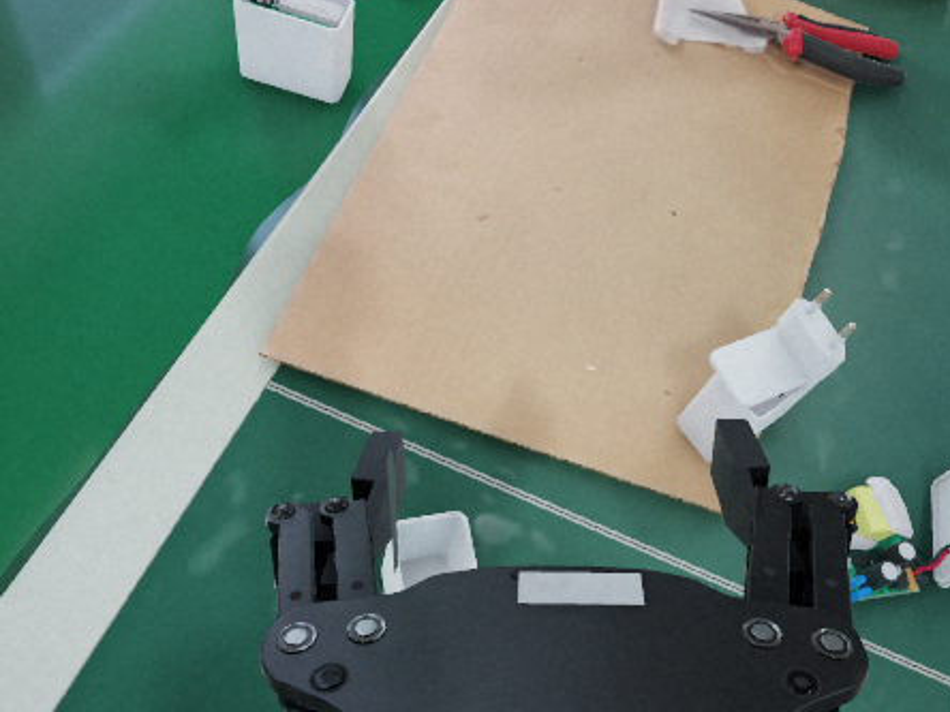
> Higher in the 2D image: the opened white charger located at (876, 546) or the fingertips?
the fingertips
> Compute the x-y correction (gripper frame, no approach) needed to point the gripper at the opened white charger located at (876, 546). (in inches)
6.3 to the right, 6.6 down
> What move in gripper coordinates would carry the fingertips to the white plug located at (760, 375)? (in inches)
3.7 to the right, 2.9 down, 6.9 forward
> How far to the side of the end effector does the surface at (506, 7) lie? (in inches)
1.2 to the left
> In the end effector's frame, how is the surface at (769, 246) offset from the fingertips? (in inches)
5.1 to the right, 2.4 down, 12.4 forward
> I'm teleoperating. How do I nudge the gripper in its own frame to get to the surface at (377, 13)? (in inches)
4.4 to the left, 2.5 up, 16.3 forward
